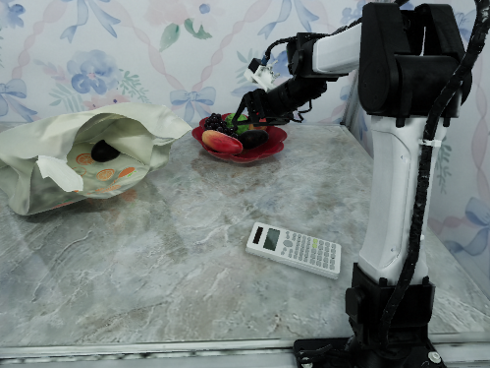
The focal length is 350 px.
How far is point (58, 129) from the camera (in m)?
0.703
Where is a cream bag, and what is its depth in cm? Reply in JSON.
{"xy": [60, 175], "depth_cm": 54.1}
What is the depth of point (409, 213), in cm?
39.3
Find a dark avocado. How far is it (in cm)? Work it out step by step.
Position in the image: (97, 153)
Opposite edges: (93, 146), (112, 160)
Size in the image = √((112 - 93)² + (160 - 146)²) = 24 px
Real size ≈ 5.8 cm
Depth = focal length × real size / size in the image = 350 × 5.8 / 24 = 84.6 cm
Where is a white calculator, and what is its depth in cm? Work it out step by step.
Position in the image: (279, 249)
Opposite edges: (250, 235), (340, 263)
Size in the image = √((340 - 250)² + (263 - 235)²) = 94 px
Real size ≈ 16.5 cm
Depth = focal length × real size / size in the image = 350 × 16.5 / 94 = 61.4 cm
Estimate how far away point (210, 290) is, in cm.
58.9
